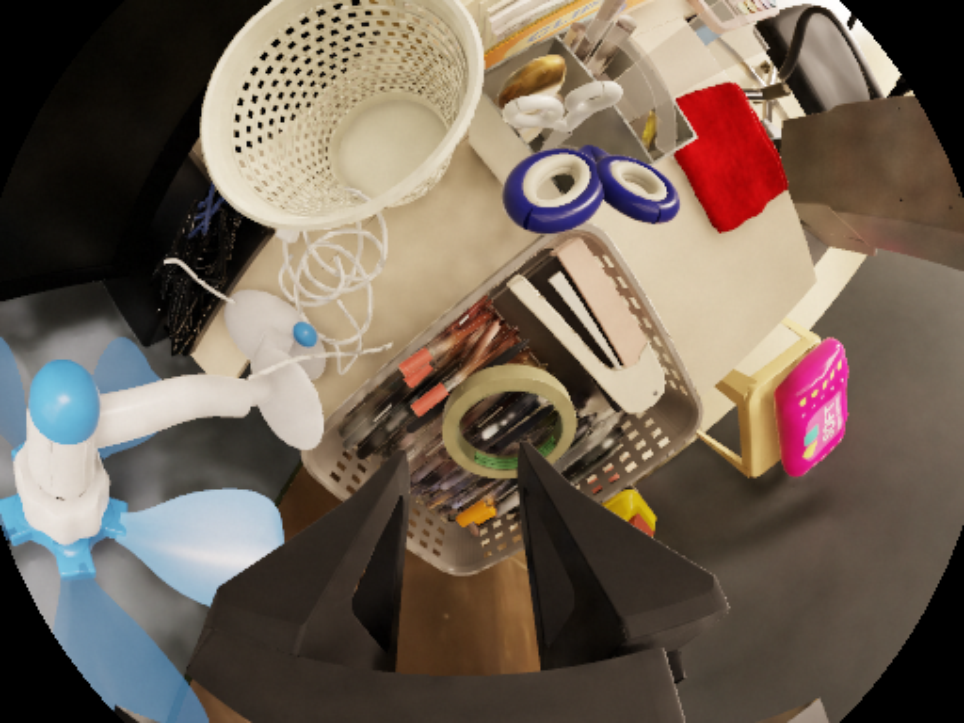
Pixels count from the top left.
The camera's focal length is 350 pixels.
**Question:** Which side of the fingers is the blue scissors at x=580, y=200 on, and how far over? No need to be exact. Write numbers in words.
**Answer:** right by four centimetres

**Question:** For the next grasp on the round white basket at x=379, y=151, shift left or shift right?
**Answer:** left

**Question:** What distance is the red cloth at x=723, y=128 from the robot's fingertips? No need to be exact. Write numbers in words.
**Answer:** thirty-six centimetres

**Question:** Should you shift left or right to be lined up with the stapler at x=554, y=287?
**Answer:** right

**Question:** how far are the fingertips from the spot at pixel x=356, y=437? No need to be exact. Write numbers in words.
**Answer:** twenty centimetres

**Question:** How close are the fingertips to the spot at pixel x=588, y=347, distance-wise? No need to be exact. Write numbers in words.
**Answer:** seventeen centimetres

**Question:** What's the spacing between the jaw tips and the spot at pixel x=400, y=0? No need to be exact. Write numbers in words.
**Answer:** twenty-one centimetres

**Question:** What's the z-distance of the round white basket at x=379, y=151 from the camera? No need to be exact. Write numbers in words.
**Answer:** twenty-four centimetres

